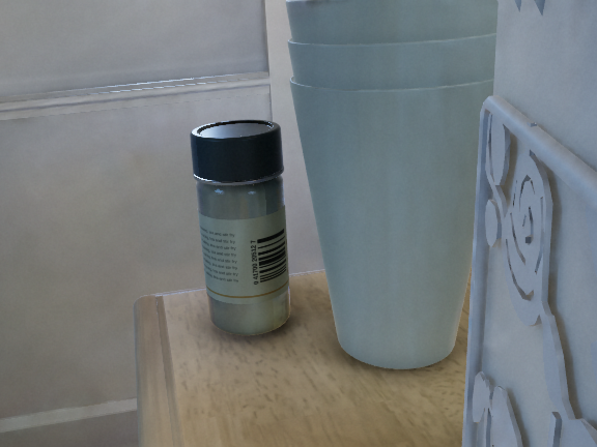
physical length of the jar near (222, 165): 0.108 meters
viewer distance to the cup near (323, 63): 0.239 meters
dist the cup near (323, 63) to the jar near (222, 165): 0.073 meters
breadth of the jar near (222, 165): 0.043 meters
